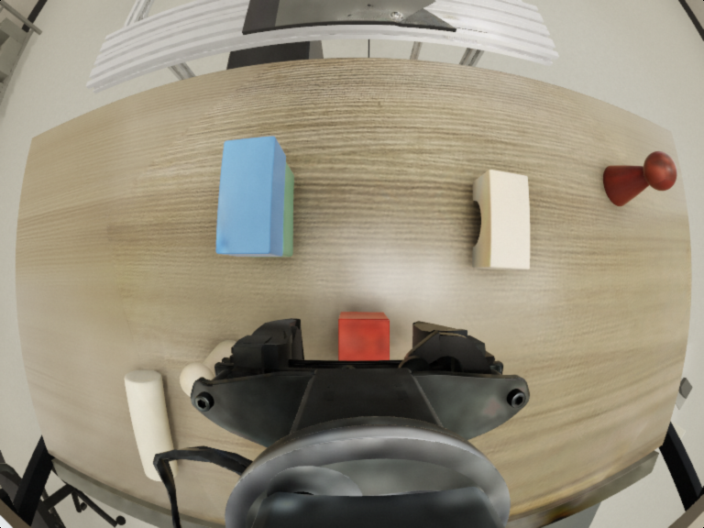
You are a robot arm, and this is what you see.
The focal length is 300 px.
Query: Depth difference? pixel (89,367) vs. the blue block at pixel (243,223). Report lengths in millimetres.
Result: About 56 millimeters further away.
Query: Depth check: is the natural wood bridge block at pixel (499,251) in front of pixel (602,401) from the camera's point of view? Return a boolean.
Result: True
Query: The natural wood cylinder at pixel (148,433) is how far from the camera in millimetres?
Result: Roughly 163 millimeters.
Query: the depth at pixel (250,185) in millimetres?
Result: 137 millimeters, roughly.
